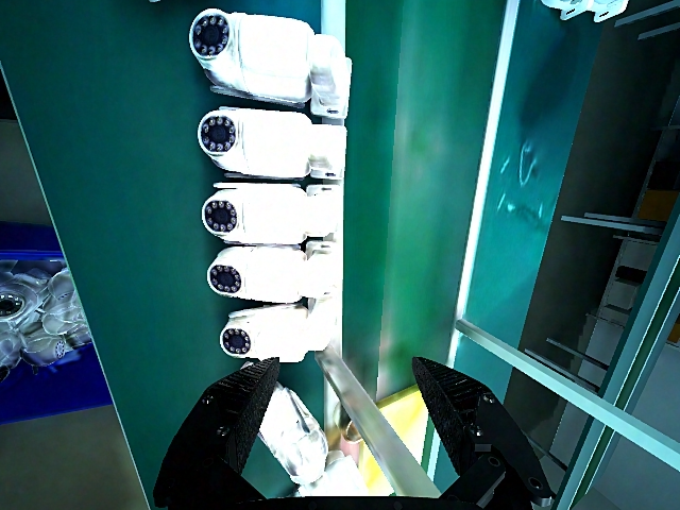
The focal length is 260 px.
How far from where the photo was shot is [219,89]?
328 millimetres

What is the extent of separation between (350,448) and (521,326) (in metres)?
0.77

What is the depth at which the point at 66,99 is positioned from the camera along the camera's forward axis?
30.7 centimetres

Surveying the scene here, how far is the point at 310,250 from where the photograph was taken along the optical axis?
0.49 meters

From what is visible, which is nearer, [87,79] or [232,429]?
[232,429]

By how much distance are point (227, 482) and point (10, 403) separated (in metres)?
1.10

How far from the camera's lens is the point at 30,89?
29.3 centimetres

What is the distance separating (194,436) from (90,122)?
0.40 metres

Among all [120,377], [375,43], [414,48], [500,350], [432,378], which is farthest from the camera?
[500,350]

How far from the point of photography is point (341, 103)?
15.90 inches

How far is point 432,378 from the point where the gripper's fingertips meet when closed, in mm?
74

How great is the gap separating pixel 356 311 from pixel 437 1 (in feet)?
2.05

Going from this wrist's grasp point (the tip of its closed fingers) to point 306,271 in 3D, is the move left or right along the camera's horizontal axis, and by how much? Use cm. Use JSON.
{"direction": "left", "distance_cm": 5.4}

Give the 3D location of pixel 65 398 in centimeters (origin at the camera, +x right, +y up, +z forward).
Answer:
(-78.2, -41.0, 74.6)

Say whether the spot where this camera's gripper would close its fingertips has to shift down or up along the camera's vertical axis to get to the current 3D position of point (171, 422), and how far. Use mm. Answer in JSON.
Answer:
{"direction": "down", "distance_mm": 233}

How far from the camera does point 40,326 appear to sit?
0.77 m

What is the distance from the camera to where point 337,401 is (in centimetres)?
65.9

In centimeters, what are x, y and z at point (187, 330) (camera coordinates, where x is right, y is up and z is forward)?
(-25.9, -12.9, 44.5)

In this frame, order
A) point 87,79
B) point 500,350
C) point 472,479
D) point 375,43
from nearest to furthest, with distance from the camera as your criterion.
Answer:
point 472,479, point 87,79, point 375,43, point 500,350

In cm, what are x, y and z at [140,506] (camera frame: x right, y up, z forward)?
(-96.7, -122.0, 127.2)

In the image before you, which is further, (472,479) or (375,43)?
(375,43)

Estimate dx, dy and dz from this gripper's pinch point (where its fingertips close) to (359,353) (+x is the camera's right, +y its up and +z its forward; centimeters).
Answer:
(4.4, -17.1, 44.6)

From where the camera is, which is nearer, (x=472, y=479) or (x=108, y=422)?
(x=472, y=479)

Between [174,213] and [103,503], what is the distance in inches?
64.87

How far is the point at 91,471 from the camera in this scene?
3.682 ft

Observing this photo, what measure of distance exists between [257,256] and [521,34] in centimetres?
75.7

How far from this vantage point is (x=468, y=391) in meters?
0.14
